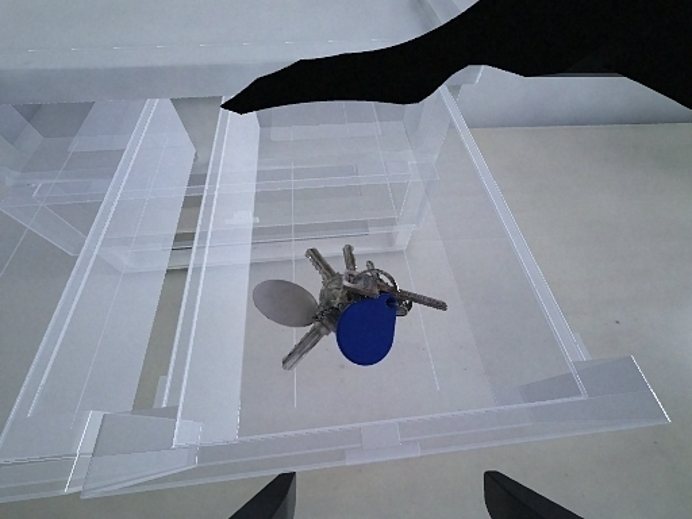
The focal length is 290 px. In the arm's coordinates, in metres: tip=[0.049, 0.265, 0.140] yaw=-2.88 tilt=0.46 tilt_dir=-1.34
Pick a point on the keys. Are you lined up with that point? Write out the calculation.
Keys: at (346, 296)
Spot straight below the gripper: (358, 454)
Offset right in the image ≈ -0.013 m
Offset up in the image ≈ 0.080 m
Image right, in the arm's axes = (cos(yaw), sin(yaw)) = (cos(-2.88), sin(-2.88)) = (-0.966, -0.259)
Image up, in the arm's axes = (-sin(yaw), cos(yaw)) = (0.259, -0.966)
Move = offset right × image right + offset up × image up = -0.013 × (-0.966, -0.259) + 0.080 × (0.259, -0.966) = (0.033, -0.074) m
Target = tip + move = (0.049, 0.265) + (0.033, -0.074) = (0.082, 0.191) m
Distance to move = √(0.033² + (-0.074)²) = 0.081 m
Lined up (within 0.02 m)? 0.081 ≥ 0.02, so no
